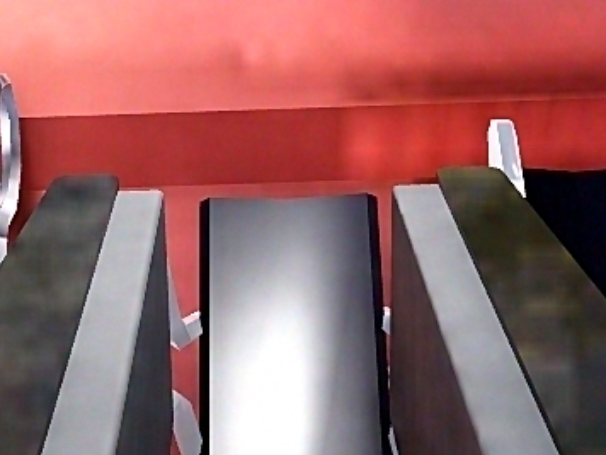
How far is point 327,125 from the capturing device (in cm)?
14.6

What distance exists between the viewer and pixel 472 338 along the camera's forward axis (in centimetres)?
6.4

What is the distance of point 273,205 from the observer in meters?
0.110

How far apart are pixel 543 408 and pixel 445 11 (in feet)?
0.336

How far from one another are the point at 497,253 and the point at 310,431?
0.112 feet

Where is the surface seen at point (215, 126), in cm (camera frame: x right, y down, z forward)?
(-1.0, -1.1, 14.5)

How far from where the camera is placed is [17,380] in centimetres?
5.9

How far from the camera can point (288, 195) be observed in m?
0.151

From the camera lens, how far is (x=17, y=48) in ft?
0.487

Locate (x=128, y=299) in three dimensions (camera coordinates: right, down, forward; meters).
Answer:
(-0.009, 0.004, 0.069)

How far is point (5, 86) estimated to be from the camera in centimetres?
13.3

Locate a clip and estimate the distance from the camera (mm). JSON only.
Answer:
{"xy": [281, 331], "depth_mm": 105}

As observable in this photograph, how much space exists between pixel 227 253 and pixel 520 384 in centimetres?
5.1

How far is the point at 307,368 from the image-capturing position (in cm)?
10.4

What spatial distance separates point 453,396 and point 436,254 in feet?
0.046
